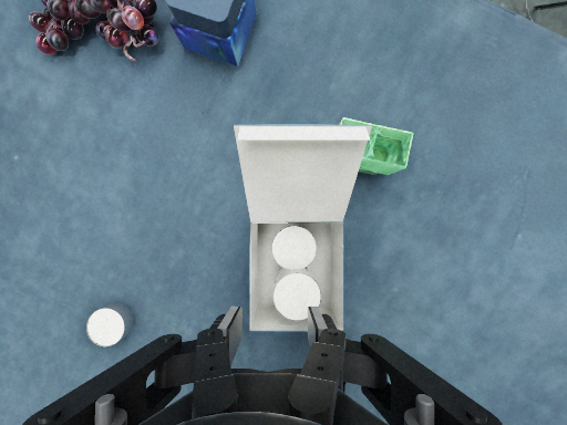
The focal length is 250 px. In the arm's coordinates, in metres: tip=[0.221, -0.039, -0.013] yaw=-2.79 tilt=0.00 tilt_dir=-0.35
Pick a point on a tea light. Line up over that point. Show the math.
Tea light: pixel (290, 293)
Going straight down, the gripper lands at: (276, 305)
Gap right in the image ≈ 0.012 m
Gap up in the image ≈ 0.009 m
Image right, in the arm's axes = (cos(yaw), sin(yaw)) = (cos(-2.79), sin(-2.79)) = (-0.939, -0.344)
Image up, in the arm's axes = (-sin(yaw), cos(yaw)) = (0.344, -0.939)
Move = gap right × image right + gap up × image up = 0.012 × (-0.939, -0.344) + 0.009 × (0.344, -0.939) = (-0.008, -0.013) m
New position = tip + move = (0.221, -0.039) + (-0.008, -0.013) = (0.213, -0.052) m
Distance to move = √((-0.008)² + (-0.013)²) = 0.015 m
Lined up already (within 0.02 m)? 0.015 < 0.02, so yes
